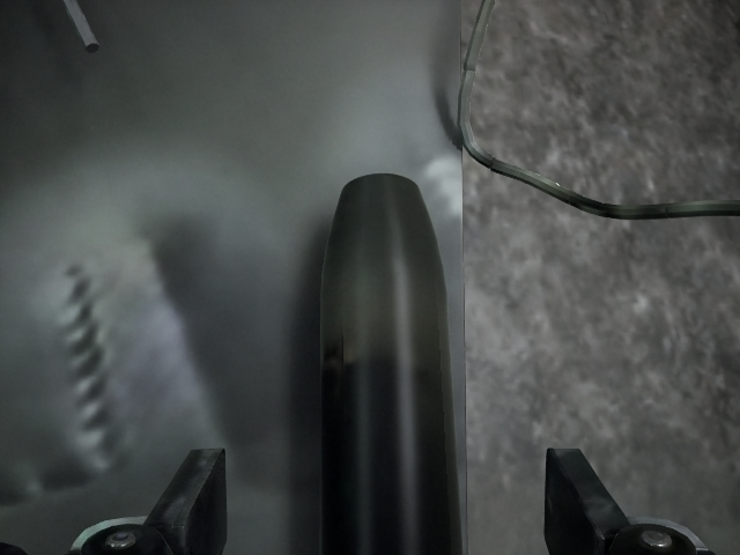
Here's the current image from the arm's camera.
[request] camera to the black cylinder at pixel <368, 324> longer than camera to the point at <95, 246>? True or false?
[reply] false
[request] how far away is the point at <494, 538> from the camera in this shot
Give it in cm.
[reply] 117.6
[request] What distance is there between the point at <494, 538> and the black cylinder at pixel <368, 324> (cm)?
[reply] 105.0
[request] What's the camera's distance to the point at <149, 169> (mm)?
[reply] 263
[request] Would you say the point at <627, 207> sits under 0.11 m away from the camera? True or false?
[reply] false
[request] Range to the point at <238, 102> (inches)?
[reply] 10.9
